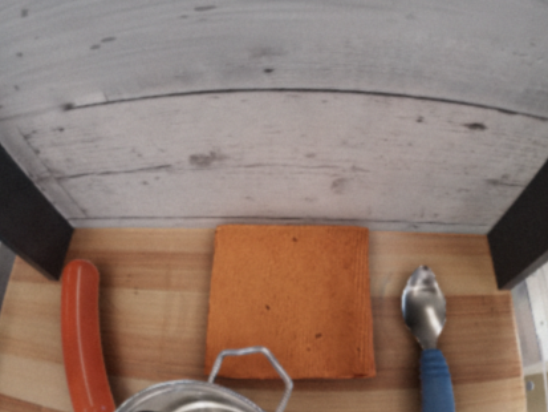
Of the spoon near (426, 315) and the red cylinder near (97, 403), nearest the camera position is the red cylinder.
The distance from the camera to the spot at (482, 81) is 0.130 m.
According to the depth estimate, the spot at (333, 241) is 0.227 m from the camera.
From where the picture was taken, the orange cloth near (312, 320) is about 0.201 m away.
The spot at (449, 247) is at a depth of 0.231 m.
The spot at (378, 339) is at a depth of 0.200 m.
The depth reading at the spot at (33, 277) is 0.238 m.
